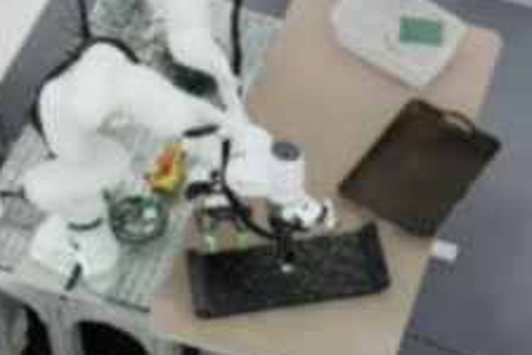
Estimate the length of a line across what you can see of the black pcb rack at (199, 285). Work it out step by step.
Actual size: about 48.3 cm
Edge pixels: (189, 285), (384, 256)
Size in the image = sqrt((384 - 189)^2 + (285 - 256)^2) = 197 px
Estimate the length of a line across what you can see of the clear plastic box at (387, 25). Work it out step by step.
Actual size: about 34.0 cm
Edge pixels: (341, 0), (449, 59)
Size in the image = sqrt((449 - 341)^2 + (59 - 0)^2) = 123 px
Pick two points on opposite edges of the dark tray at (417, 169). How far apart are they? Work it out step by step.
Actual size: about 28.0 cm
Edge pixels: (378, 136), (460, 199)
Size in the image = sqrt((460 - 378)^2 + (199 - 136)^2) = 103 px
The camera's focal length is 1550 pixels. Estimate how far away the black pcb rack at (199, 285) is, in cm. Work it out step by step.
Depth = focal length * actual size / size in the image = 1550 * 48.3 / 197 = 380.0 cm
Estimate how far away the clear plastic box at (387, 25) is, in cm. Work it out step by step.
Depth = focal length * actual size / size in the image = 1550 * 34.0 / 123 = 428.5 cm
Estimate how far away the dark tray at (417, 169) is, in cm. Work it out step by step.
Depth = focal length * actual size / size in the image = 1550 * 28.0 / 103 = 421.4 cm
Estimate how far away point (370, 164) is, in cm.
405.0
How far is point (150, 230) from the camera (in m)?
4.011
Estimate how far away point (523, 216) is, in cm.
508.8
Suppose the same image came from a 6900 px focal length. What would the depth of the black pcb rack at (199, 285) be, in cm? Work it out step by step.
Depth = focal length * actual size / size in the image = 6900 * 48.3 / 197 = 1691.7 cm
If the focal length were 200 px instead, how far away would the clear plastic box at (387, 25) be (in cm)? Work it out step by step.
Depth = focal length * actual size / size in the image = 200 * 34.0 / 123 = 55.3 cm
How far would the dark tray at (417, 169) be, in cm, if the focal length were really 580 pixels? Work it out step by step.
Depth = focal length * actual size / size in the image = 580 * 28.0 / 103 = 157.7 cm
